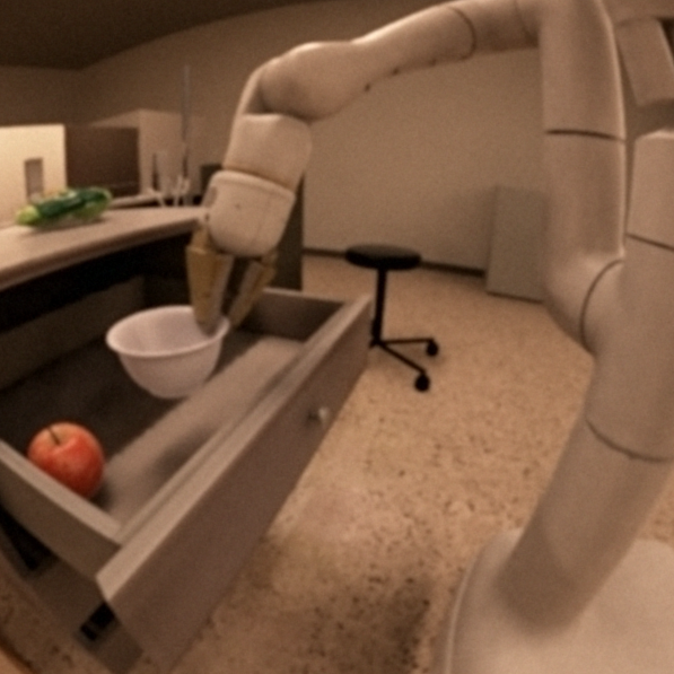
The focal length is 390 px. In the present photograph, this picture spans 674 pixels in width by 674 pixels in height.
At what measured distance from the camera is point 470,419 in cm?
145.8

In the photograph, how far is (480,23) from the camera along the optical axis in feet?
1.30

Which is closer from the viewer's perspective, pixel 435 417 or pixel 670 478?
pixel 670 478

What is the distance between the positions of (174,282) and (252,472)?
1.802 ft

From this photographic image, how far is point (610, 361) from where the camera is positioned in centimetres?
35.7

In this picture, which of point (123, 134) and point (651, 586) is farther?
point (123, 134)

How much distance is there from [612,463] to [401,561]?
68.2cm

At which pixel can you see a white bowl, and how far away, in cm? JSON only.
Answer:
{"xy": [160, 351], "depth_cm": 40.3}

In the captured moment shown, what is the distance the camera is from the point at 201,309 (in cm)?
37.1

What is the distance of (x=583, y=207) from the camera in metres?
0.40

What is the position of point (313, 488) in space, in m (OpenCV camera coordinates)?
(-0.066, 0.445, 1.099)

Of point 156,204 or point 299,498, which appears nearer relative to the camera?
point 299,498

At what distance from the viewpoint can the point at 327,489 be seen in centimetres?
109.9

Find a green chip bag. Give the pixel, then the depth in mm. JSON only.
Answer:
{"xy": [87, 206], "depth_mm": 517}

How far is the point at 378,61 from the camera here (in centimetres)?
32.9

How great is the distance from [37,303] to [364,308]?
0.77 m

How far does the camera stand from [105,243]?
39.3 cm

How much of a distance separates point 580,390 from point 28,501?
2.06m

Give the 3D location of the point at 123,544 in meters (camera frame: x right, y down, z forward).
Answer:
(-0.130, 0.128, 0.194)
